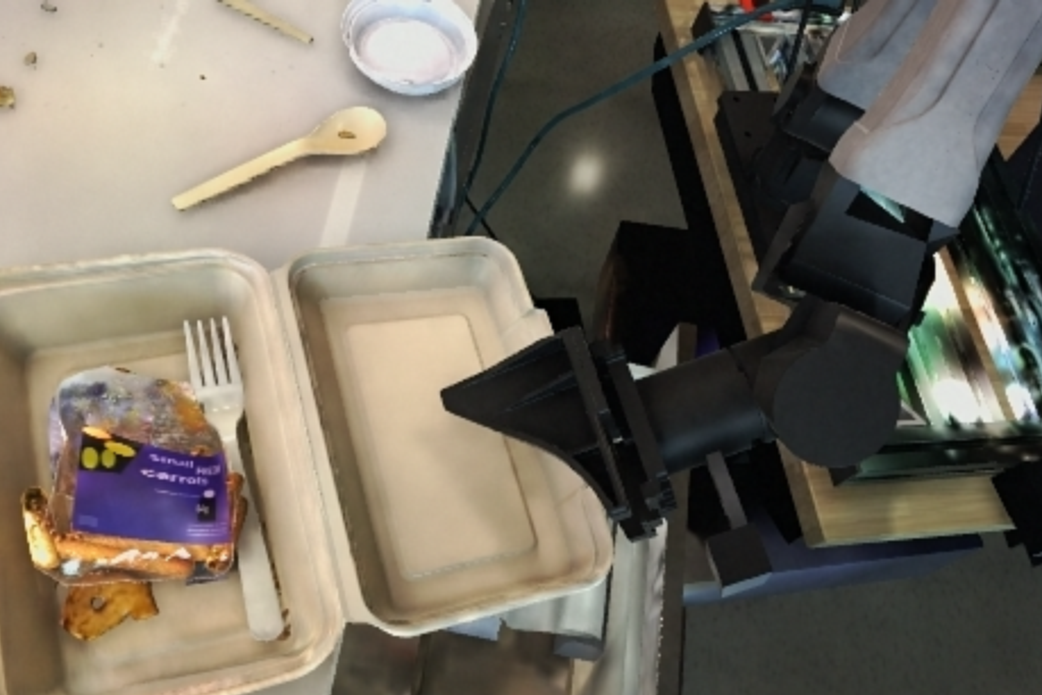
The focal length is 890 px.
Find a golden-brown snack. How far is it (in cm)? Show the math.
Location: (114, 605)
Edge pixels: (106, 584), (111, 628)
Span in pixels = √((111 − 106)² + (628 − 584)²) = 44 px
Physical span ≈ 2.2 cm
Depth = focal length × physical span / span in pixels = 890 × 2.2 / 44 = 44.5 cm
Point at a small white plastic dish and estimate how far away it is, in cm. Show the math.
Location: (437, 32)
Edge pixels: (347, 47), (476, 47)
Span in pixels = 476 − 347 = 129 px
Physical span ≈ 9.1 cm
Depth = focal length × physical span / span in pixels = 890 × 9.1 / 129 = 62.8 cm
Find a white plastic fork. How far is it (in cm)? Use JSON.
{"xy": [230, 407], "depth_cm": 50.1}
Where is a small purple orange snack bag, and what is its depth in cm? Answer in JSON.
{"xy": [180, 516], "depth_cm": 43.2}
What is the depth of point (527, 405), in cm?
47.3
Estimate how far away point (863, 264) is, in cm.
45.4
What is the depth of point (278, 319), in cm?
48.5
